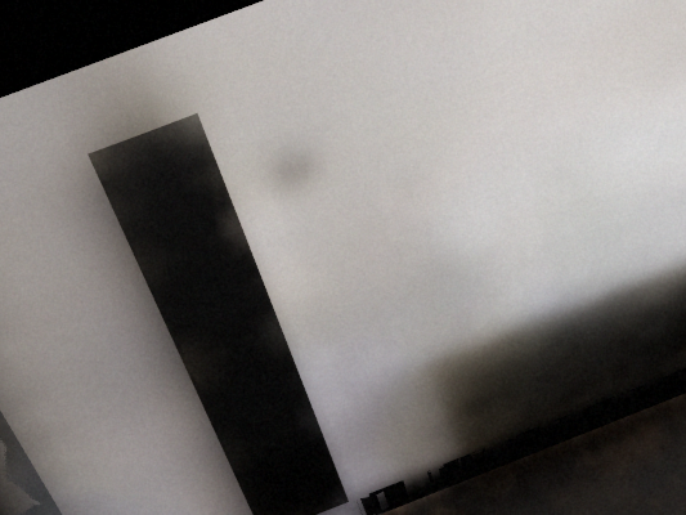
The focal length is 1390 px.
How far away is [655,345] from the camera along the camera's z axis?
4679 mm

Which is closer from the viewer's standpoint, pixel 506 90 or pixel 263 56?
pixel 263 56

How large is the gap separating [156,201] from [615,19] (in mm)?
1385

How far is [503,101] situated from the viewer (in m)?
3.95

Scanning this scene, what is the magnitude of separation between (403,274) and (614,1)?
3.348 feet

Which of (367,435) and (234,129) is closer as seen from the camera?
(234,129)

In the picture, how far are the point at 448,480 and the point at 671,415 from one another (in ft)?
2.64

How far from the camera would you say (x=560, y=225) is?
4270mm

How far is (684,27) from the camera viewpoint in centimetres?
397.3

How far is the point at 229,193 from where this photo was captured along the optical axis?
3885 millimetres

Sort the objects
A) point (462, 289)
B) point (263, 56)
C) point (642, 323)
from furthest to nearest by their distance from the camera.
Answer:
1. point (642, 323)
2. point (462, 289)
3. point (263, 56)

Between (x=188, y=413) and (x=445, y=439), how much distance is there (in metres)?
0.91

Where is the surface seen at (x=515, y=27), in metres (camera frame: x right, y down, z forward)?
(0.477, -0.635, 3.824)

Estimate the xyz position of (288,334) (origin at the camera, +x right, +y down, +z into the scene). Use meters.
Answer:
(-0.165, 0.234, 4.228)

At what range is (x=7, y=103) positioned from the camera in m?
3.55

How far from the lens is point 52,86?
140.13 inches

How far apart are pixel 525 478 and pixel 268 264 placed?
4.314 feet

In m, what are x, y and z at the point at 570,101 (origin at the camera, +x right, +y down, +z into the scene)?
(0.661, -0.454, 4.014)

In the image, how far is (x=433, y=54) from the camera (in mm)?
3804

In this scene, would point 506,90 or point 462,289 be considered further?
point 462,289

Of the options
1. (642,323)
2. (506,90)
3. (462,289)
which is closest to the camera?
(506,90)

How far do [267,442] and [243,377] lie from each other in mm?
292

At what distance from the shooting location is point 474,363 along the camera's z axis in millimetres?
4503
